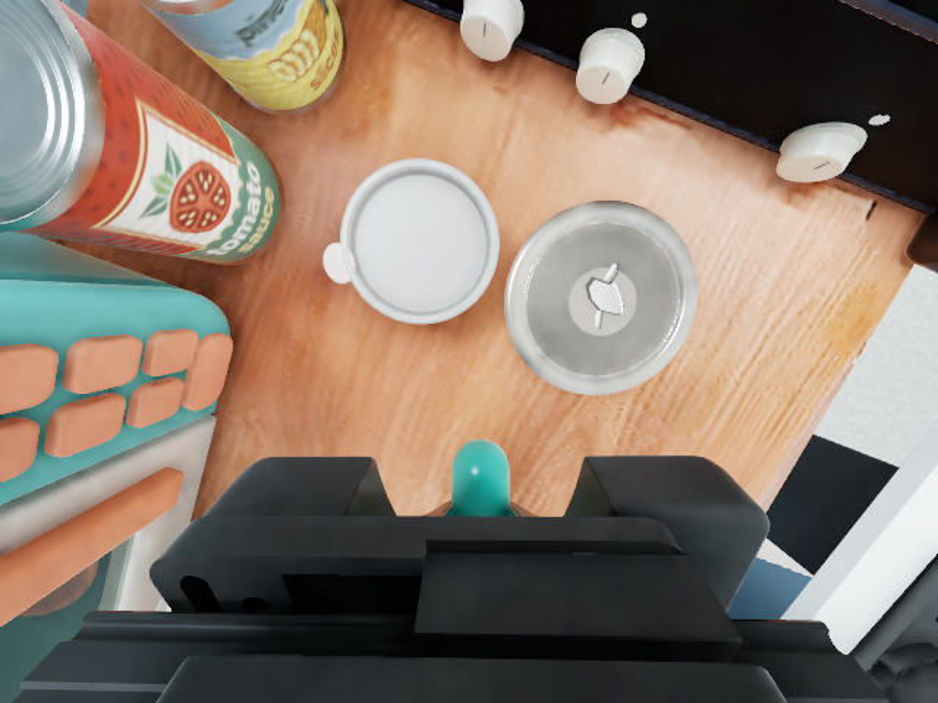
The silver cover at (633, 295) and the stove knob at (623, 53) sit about 100 mm from each other.
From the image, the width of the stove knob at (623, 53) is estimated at 25 mm.
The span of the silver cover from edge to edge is 102 mm.
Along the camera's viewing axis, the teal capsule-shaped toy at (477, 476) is 124 mm out.
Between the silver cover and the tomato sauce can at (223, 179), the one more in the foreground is the tomato sauce can.
